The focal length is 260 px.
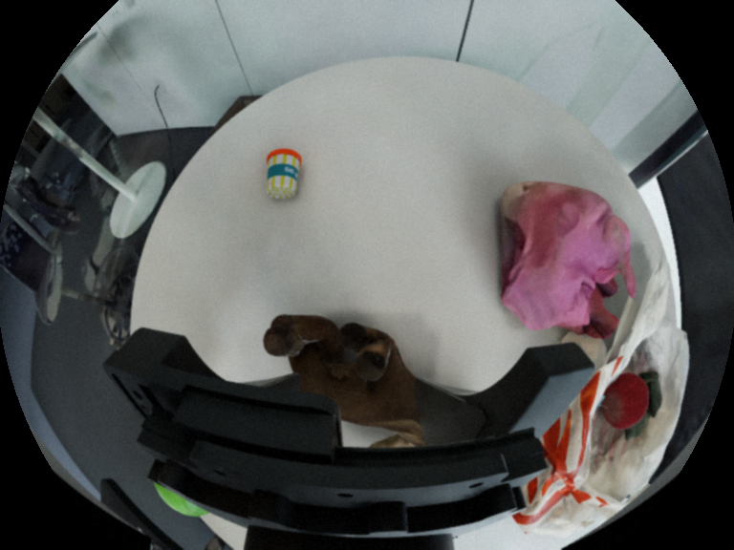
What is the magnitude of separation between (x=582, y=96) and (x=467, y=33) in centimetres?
50.2

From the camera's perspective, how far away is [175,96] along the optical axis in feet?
3.438

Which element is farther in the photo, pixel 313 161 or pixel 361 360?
pixel 313 161

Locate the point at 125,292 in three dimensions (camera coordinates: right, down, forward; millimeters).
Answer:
(-1429, 105, 1030)

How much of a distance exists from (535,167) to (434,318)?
294 millimetres

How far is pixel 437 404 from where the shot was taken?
10.8cm

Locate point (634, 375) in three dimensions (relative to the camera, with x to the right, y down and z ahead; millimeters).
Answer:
(343, 129, 178)

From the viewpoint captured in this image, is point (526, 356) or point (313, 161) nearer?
point (526, 356)

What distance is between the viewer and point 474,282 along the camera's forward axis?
0.265 meters

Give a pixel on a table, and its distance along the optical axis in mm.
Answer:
(151,179), 1210 mm

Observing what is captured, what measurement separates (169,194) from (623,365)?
2.109 ft

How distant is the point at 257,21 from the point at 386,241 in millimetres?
1169

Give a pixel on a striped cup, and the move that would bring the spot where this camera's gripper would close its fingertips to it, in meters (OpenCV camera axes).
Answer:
(277, 164), offset (-0.096, -0.194, 0.107)

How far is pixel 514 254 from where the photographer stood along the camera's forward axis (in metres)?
0.231

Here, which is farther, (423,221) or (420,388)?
(423,221)

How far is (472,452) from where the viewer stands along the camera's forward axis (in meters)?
0.036

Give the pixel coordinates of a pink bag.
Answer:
[554, 264]

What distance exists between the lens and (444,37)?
59.3 cm

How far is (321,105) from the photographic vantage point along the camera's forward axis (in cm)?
34.0

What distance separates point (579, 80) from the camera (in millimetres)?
500
